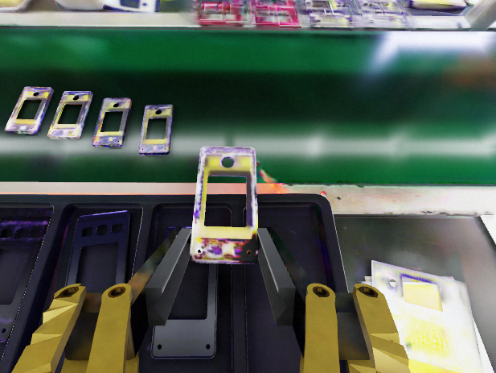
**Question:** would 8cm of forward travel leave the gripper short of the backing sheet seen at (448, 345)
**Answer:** no

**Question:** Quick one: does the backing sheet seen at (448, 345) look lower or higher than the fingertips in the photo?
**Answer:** lower

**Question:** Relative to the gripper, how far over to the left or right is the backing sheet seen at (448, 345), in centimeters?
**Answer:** right: 25.9

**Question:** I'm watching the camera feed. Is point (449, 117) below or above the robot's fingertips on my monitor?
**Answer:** above

